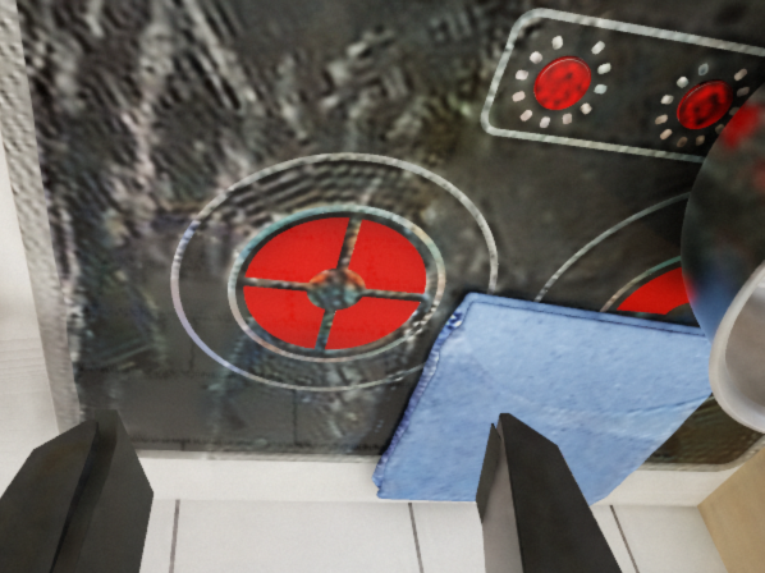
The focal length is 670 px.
- TCP lateral offset to the point at <720, 265>: 86 millimetres to the right
- the point at <720, 265> along-axis distance ahead of gripper: 47 millimetres
- the point at <619, 251> left or right of hand: Right
